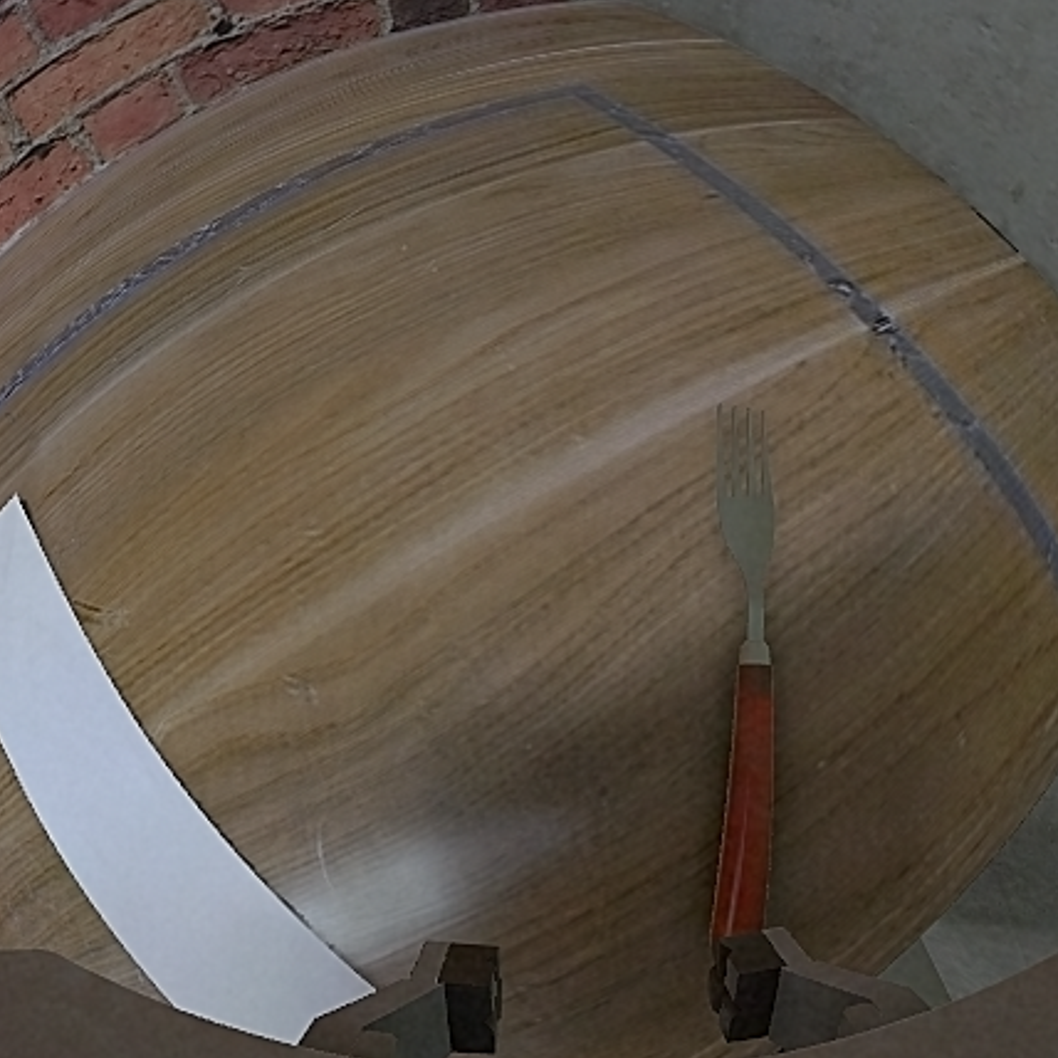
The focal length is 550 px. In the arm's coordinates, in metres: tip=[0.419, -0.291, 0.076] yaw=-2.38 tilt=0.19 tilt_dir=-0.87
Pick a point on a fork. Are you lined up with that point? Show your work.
Fork: at (752, 846)
Where the gripper would land: (587, 891)
Error right in the image: about 0.050 m
Error up in the image: about 0.013 m
Image right, in the arm's axes = (cos(yaw), sin(yaw)) = (cos(-2.38), sin(-2.38)) = (-0.724, -0.690)
Image up, in the arm's axes = (-sin(yaw), cos(yaw)) = (0.690, -0.724)
Move = error right * image right + error up * image up = 0.050 * (-0.724, -0.690) + 0.013 * (0.690, -0.724) = (-0.027, -0.044) m
Target = tip + move = (0.419, -0.291) + (-0.027, -0.044) = (0.392, -0.335) m
Distance to move = sqrt((-0.027)^2 + (-0.044)^2) = 0.052 m
Lined up (within 0.02 m)? 0.052 >= 0.02, so no
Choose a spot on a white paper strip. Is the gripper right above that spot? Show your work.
White paper strip: at (241, 952)
Where the gripper would land: (587, 891)
Error right in the image: about -0.119 m
Error up in the image: about -0.037 m
Image right, in the arm's axes = (cos(yaw), sin(yaw)) = (cos(-2.38), sin(-2.38)) = (-0.724, -0.690)
Image up, in the arm's axes = (-sin(yaw), cos(yaw)) = (0.690, -0.724)
Move = error right * image right + error up * image up = -0.119 * (-0.724, -0.690) + (-0.037) * (0.690, -0.724) = (0.061, 0.109) m
Target = tip + move = (0.419, -0.291) + (0.061, 0.109) = (0.480, -0.182) m
Distance to move = sqrt(0.061^2 + 0.109^2) = 0.125 m
Lined up (within 0.02 m)? 0.125 >= 0.02, so no
